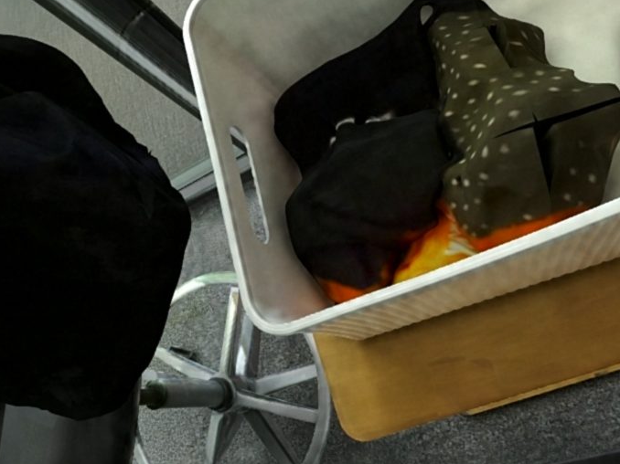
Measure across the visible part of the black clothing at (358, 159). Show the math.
Real size ≈ 24.1 cm
Opposite edges: (332, 301), (382, 30)
Apparent size = √((382 - 332)² + (301 - 30)²) = 276 px
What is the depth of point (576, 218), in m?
0.245
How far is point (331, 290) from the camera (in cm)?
43.3
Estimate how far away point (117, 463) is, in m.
0.517
